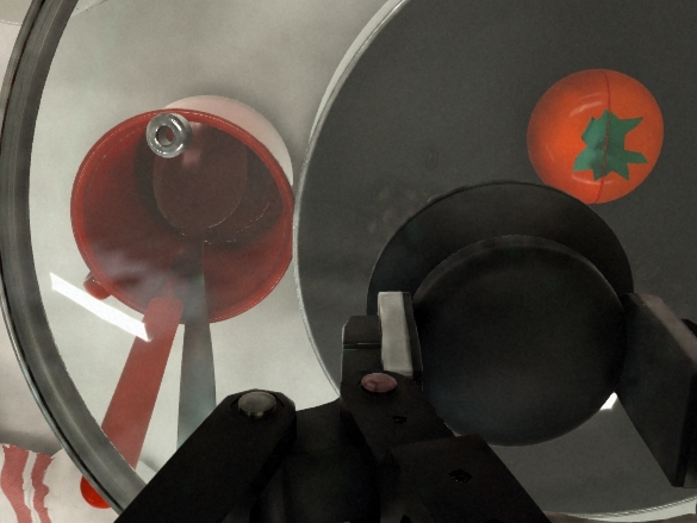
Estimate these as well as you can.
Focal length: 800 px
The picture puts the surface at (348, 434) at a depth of 4.6 inches.
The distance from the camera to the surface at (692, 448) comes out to 5.2 inches.
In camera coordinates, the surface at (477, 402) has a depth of 6.2 inches.
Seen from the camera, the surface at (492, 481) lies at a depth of 3.6 inches.
